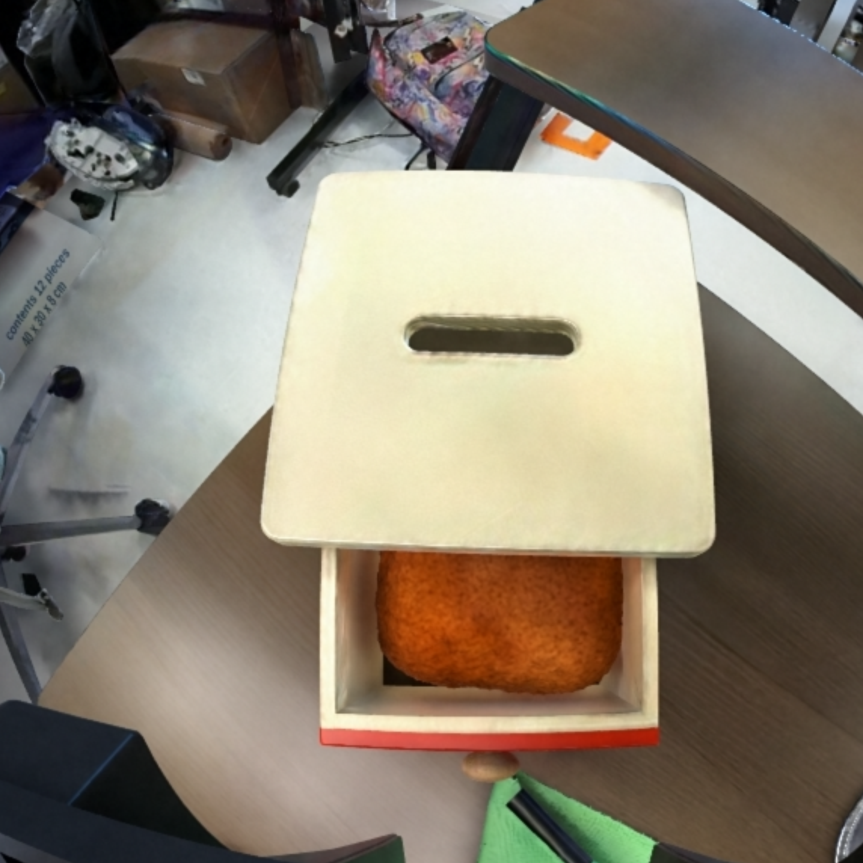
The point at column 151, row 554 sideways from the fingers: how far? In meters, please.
left 0.20
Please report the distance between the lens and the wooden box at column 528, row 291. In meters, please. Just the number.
0.21
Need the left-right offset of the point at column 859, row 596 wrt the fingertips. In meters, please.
right 0.18
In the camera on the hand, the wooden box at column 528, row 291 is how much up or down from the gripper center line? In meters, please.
up 0.13
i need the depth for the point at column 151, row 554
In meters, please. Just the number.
0.30
